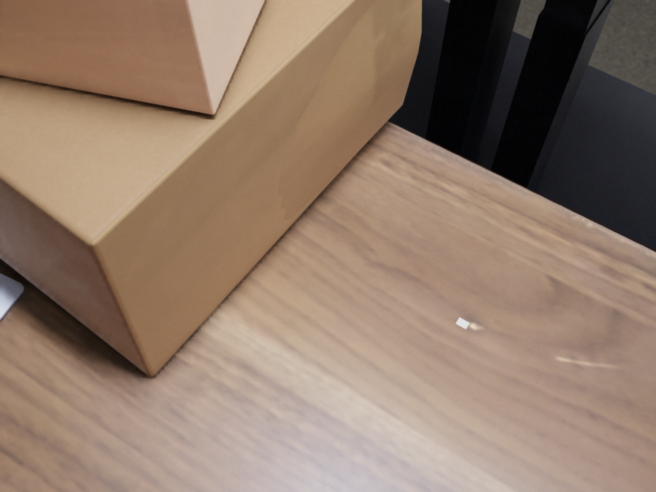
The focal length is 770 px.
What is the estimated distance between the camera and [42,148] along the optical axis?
199 mm

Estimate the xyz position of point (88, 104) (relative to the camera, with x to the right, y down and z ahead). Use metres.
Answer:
(-0.064, -0.038, 0.207)

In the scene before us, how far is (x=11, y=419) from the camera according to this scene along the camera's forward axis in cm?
25.5

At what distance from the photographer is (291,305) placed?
0.277 meters

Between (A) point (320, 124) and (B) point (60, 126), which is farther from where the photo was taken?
(A) point (320, 124)

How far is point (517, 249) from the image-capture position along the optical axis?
29.0 cm

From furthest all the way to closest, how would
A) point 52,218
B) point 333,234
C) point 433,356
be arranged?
point 333,234, point 433,356, point 52,218

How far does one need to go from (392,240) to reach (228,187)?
8.4 centimetres

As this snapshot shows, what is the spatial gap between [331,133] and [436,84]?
67.1 centimetres

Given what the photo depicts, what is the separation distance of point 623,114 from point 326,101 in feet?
3.296

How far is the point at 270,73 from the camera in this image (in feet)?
0.703

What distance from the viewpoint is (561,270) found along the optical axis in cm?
28.5

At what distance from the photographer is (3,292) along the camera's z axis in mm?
277

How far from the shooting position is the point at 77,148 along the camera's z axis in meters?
0.199

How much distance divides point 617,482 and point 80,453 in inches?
6.80

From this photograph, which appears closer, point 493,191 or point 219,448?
point 219,448

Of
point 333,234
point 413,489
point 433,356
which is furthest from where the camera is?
point 333,234

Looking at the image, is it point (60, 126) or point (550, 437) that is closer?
point (60, 126)

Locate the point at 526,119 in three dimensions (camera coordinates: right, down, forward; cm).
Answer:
(22.3, -14.3, 86.6)

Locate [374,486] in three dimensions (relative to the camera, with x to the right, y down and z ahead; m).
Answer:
(0.015, 0.076, 0.245)

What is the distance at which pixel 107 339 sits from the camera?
0.851ft

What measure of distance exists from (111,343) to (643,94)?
109.0 centimetres

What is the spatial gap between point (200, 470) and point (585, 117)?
3.352 ft
